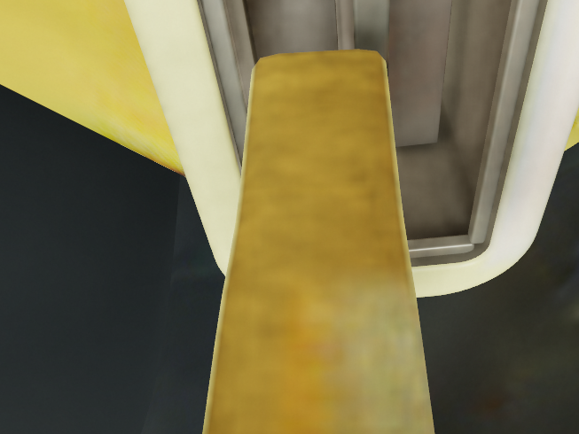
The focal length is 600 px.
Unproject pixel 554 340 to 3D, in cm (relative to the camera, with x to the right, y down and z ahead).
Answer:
(16.2, 7.6, 37.2)

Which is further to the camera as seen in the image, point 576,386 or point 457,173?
point 576,386

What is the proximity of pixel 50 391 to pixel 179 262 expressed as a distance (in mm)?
255

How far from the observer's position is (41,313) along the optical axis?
70.9cm

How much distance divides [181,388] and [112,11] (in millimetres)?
484

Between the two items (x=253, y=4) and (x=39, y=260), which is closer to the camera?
(x=253, y=4)

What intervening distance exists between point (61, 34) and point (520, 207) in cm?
26.9

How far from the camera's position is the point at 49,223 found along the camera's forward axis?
30.81 inches

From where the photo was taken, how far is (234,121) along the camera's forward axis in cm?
19.0

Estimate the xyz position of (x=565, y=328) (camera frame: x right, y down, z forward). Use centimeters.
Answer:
(16.9, 6.8, 37.3)

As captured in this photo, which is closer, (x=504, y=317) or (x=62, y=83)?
(x=62, y=83)

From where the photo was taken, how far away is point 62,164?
33.44 inches

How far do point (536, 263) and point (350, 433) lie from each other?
1.263 feet

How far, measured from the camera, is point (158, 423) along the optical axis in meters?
0.685

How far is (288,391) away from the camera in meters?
0.079

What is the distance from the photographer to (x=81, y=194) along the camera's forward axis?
2.755 feet

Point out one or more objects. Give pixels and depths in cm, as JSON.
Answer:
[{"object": "bread slice", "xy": [330, 342], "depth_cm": 8.3}]

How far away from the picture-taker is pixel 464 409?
0.387 m
